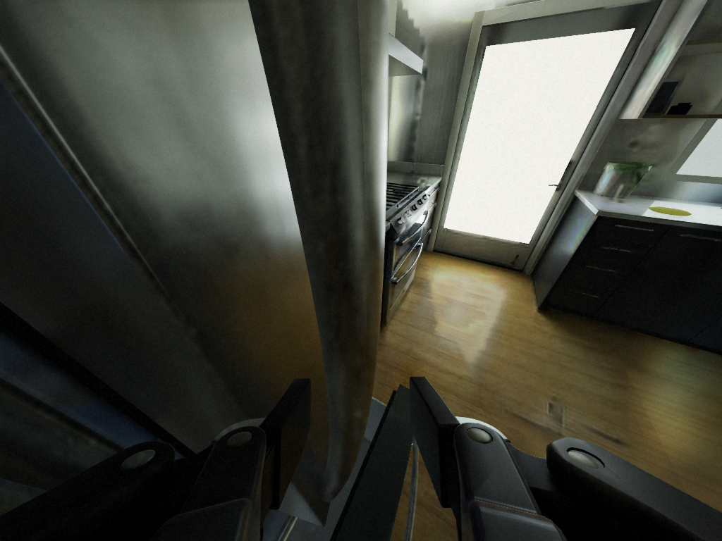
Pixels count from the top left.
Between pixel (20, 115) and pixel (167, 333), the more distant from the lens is pixel (167, 333).
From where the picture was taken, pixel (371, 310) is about 7.6cm away.
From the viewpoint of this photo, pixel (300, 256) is 15.1cm away.
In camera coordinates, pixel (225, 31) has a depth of 7.6cm.
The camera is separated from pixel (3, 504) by 8.5cm.
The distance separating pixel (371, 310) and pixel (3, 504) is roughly 16.4cm.
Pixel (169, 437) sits 32.0cm from the camera.
